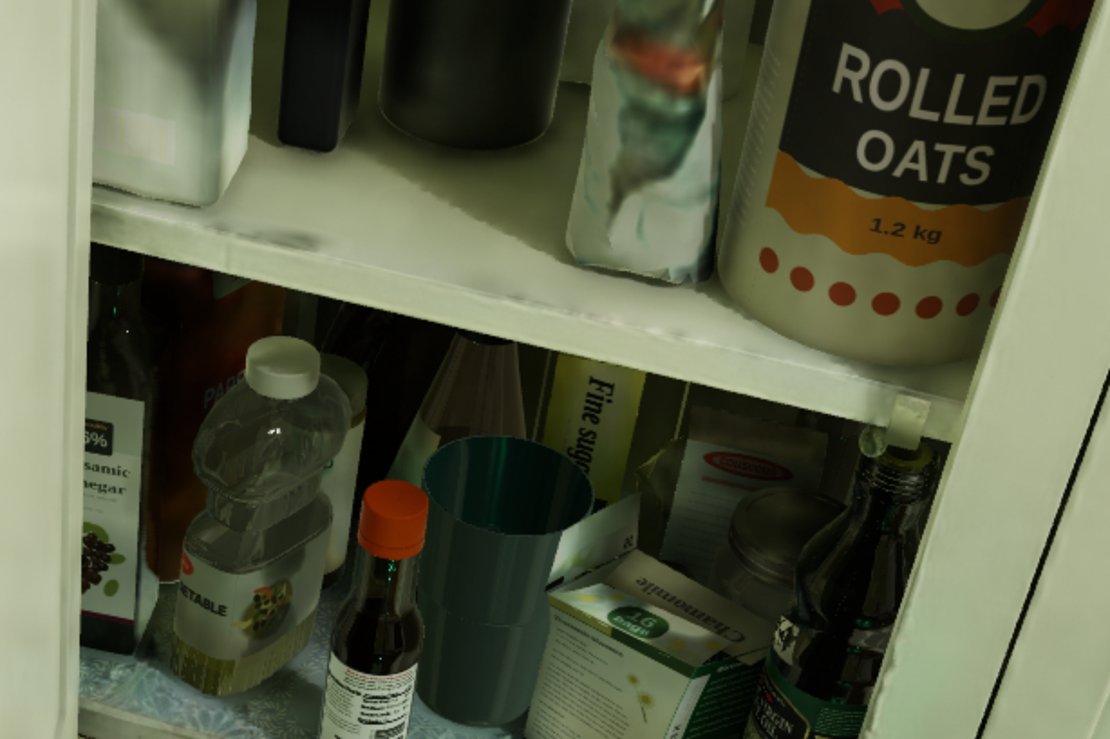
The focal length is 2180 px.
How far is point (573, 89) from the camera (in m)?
1.10
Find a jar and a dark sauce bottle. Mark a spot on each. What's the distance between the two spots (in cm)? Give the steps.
Jar: pixel (483, 55), depth: about 100.8 cm
Dark sauce bottle: pixel (369, 703), depth: about 108.4 cm
Difference in the image plane: about 31.1 cm
Depth difference = 108.4 - 100.8 = 7.6 cm
Distance = sqrt(difference in the image plane^2 + depth difference^2) = sqrt(31.1^2 + 7.6^2) = 32.0 cm
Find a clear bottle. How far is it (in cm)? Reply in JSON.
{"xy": [270, 492], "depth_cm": 106.9}
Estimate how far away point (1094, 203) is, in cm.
81.0
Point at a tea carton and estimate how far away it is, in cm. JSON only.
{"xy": [653, 703], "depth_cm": 107.2}
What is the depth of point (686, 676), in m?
1.05
